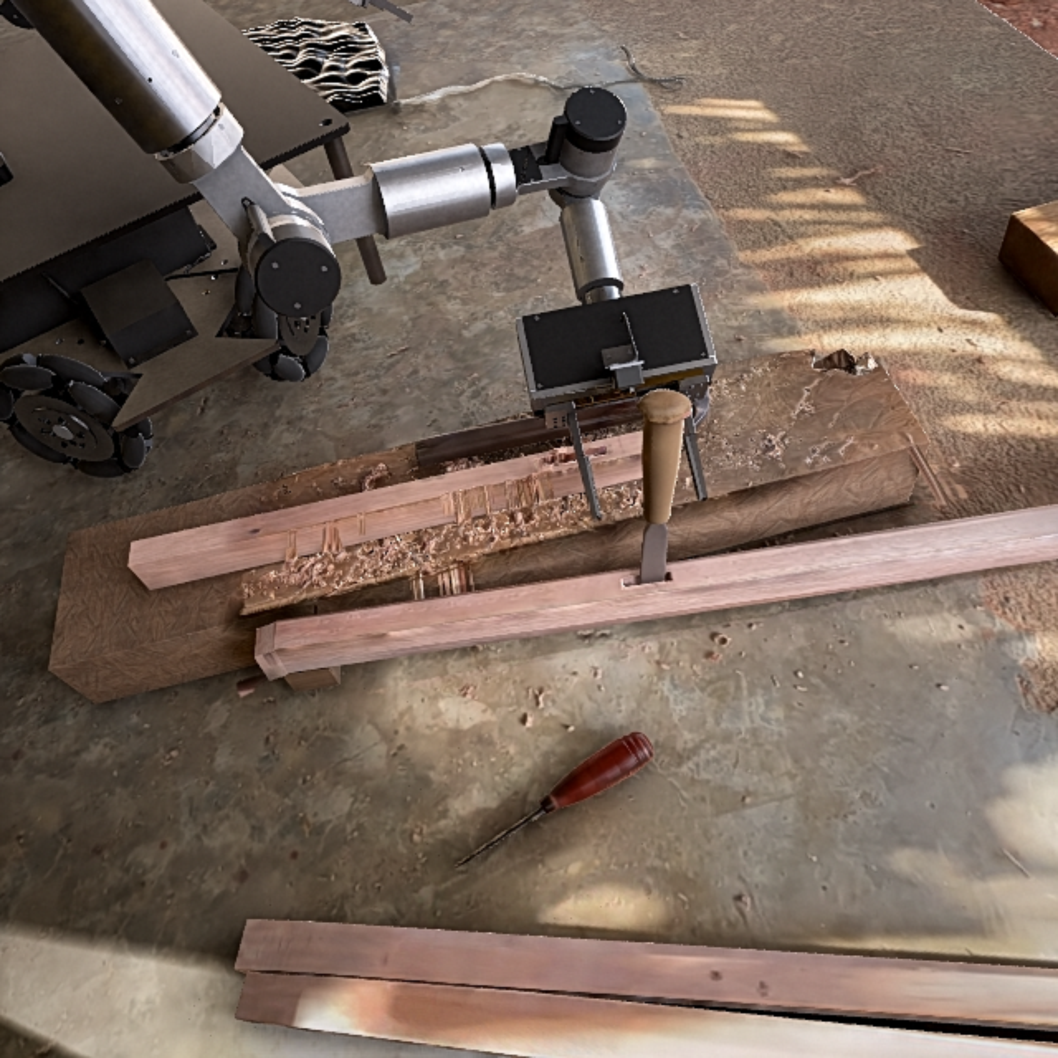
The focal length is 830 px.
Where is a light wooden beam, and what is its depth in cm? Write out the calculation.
Position in the image: (372, 521)
Edge pixels: (348, 494), (359, 543)
Size in pixels = √((359 - 348)² + (543 - 494)²) = 50 px
True size ≈ 4.9 cm
Depth = focal length · true size / size in pixels = 830 · 4.9 / 50 = 81.3 cm
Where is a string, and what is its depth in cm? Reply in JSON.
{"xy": [452, 90], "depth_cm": 148.5}
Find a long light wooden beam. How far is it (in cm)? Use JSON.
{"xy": [505, 624], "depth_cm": 76.8}
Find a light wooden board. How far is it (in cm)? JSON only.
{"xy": [386, 953], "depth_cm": 64.2}
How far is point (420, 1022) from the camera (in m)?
0.613
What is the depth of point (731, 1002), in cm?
59.2
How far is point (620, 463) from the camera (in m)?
0.781
